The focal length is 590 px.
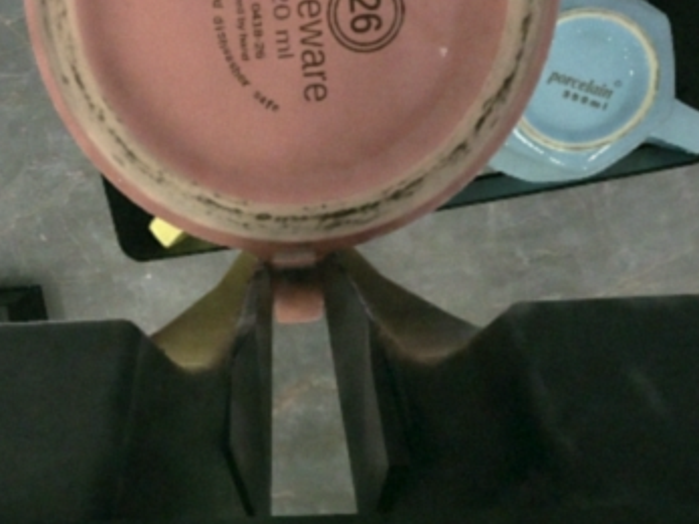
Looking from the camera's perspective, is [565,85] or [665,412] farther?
[565,85]

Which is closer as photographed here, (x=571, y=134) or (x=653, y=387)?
(x=653, y=387)

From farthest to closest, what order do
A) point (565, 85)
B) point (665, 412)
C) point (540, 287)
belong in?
1. point (540, 287)
2. point (565, 85)
3. point (665, 412)

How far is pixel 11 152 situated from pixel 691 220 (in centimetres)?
41.4

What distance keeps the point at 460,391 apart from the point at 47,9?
78 mm

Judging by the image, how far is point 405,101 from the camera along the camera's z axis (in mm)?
96

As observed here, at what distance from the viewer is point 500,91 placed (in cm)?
9.4

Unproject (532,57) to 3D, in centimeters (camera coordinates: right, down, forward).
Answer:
(2.7, -3.2, 9.3)

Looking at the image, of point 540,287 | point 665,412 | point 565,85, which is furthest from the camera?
point 540,287

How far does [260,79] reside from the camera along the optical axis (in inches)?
3.60

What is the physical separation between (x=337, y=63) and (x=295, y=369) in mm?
324

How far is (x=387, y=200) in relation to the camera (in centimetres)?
9.7

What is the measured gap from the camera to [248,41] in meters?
0.089

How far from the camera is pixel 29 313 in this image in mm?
381

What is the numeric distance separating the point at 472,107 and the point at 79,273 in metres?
0.359

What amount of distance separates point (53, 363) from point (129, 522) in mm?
11

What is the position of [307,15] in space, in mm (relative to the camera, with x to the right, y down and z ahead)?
(-7, -39, 90)

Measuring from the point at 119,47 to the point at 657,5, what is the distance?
293mm

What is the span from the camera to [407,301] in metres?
0.097

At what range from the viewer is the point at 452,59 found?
0.095 meters

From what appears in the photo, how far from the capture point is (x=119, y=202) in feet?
0.988

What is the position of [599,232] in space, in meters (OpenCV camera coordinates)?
(0.138, -0.018, 0.360)
